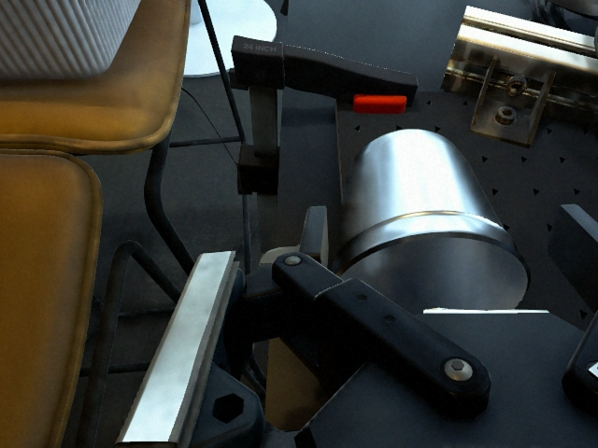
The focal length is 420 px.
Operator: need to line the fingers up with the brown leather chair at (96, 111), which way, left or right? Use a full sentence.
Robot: To center on the brown leather chair at (96, 111), the arm must translate left.
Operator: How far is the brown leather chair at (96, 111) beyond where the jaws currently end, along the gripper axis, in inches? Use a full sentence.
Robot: The approach-axis offset between the TCP and the brown leather chair at (96, 111) is 3.9 in.
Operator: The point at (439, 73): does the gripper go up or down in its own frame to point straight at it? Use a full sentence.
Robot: For pointing at the point at (439, 73), the required vertical shift in the gripper frame is up.
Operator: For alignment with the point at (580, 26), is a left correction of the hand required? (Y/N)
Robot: N.
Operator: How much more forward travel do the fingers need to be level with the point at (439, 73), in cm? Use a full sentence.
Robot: For the fingertips to be even with the point at (439, 73), the arm must advance 18.1 cm.
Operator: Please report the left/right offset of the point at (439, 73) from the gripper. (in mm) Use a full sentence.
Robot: Seen from the wrist camera, the point at (439, 73) is offset from the fingertips by 30 mm right.
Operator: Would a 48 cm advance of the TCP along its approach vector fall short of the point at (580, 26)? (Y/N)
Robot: N.
